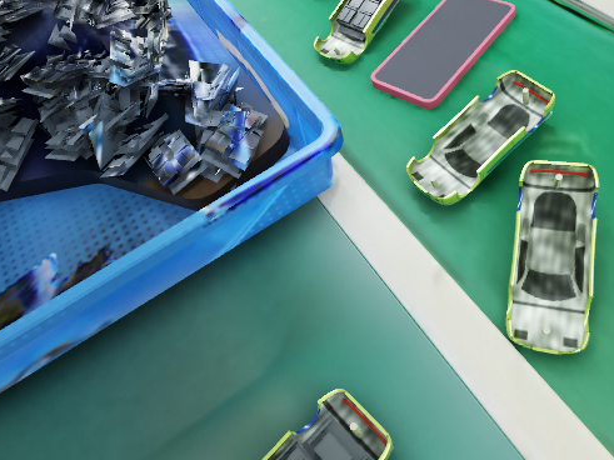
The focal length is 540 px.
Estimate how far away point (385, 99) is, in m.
0.553
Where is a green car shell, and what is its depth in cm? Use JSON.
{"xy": [552, 243], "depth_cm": 41.5}
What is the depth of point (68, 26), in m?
0.536
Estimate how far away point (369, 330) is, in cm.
40.3
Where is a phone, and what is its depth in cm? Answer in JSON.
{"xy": [445, 44], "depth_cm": 56.8}
